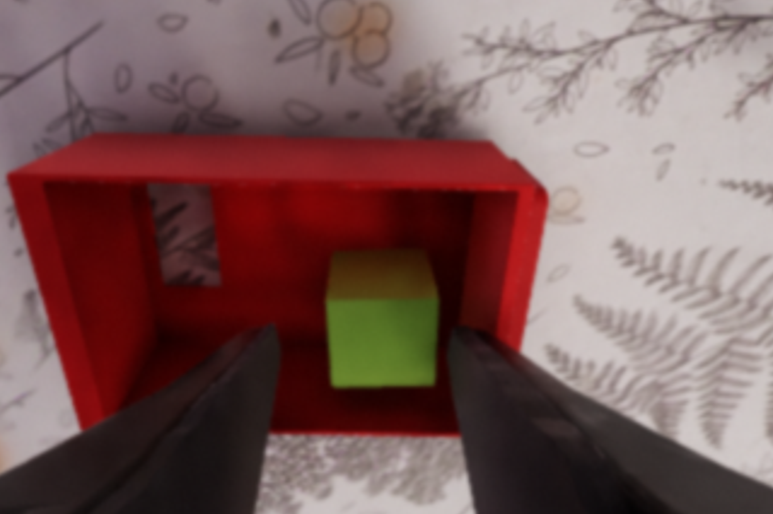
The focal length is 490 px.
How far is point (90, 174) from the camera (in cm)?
9.0
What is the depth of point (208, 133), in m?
0.120
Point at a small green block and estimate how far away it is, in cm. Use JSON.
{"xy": [380, 312], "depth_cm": 10.9}
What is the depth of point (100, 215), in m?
0.110
